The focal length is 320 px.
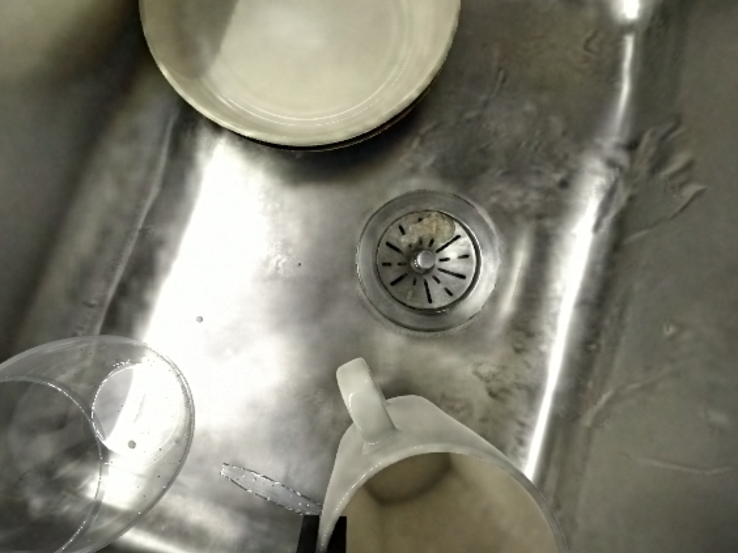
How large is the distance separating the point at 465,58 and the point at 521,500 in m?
0.308

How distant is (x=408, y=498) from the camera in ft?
0.698

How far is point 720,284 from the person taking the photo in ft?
0.550

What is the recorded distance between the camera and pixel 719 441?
14.8 centimetres

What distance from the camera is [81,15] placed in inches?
7.66

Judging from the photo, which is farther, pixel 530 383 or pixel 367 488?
pixel 530 383

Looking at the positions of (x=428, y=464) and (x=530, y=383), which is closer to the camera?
(x=428, y=464)

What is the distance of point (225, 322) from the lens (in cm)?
24.5

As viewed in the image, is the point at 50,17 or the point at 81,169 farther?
the point at 81,169

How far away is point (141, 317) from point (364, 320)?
178 millimetres

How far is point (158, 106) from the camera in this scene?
25.2 centimetres

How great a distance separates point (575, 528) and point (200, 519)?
0.253 meters

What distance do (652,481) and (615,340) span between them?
0.262ft

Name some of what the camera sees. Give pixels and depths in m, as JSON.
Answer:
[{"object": "glass bowl", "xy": [34, 496], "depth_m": 0.188}, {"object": "clear utensil", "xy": [284, 500], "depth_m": 0.226}, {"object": "sink strainer", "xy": [418, 276], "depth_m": 0.281}]

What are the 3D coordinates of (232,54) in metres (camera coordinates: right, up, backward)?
(-0.108, 0.174, -0.239)

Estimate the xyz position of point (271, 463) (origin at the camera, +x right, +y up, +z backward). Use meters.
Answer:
(-0.075, -0.142, -0.236)

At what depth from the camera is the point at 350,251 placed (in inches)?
10.15

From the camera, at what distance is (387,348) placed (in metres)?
0.251
